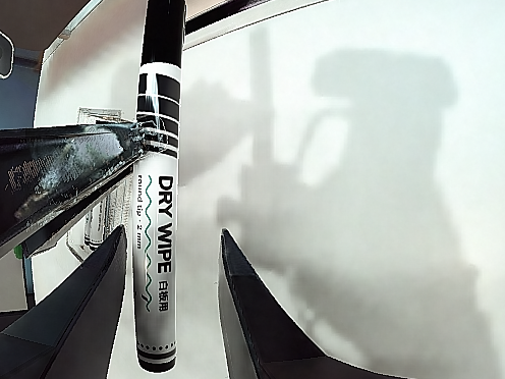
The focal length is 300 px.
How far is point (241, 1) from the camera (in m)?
0.20
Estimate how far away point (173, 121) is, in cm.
9.8
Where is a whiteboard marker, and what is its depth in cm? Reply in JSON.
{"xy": [151, 325], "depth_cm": 8.7}
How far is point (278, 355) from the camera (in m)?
0.05
